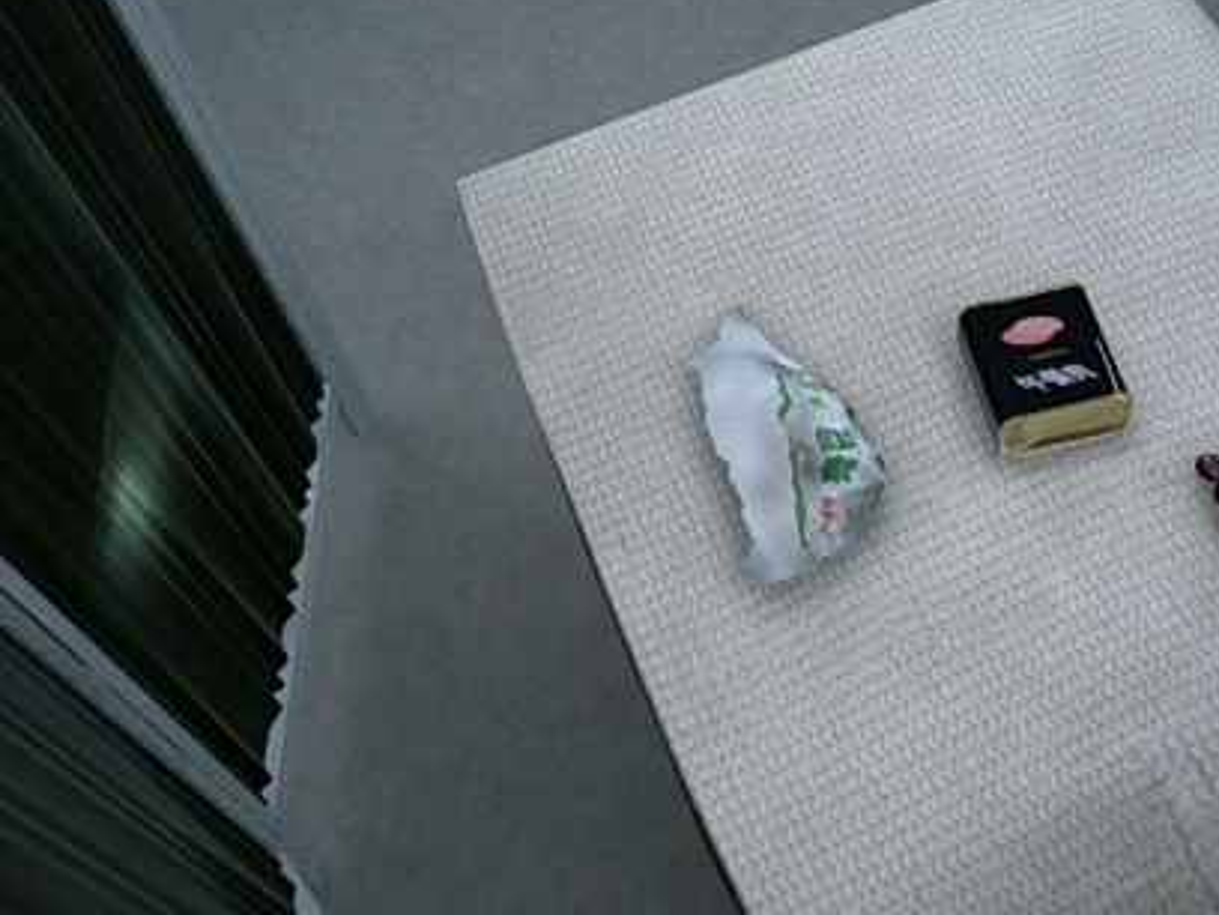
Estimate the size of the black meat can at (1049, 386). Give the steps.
True span ≈ 10.7 cm
Opposite edges: (1016, 293), (1071, 445)
Span in the image = √((1071 - 1016)² + (445 - 293)²) = 162 px
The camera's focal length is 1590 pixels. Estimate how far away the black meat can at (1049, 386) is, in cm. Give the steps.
Distance = focal length · true span / span in the image = 1590 · 10.7 / 162 = 105.0 cm
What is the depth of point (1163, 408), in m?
1.073
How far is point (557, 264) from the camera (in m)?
1.177
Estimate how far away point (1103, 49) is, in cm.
125.6
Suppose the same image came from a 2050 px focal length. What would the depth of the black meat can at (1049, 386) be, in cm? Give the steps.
Distance = focal length · true span / span in the image = 2050 · 10.7 / 162 = 135.4 cm
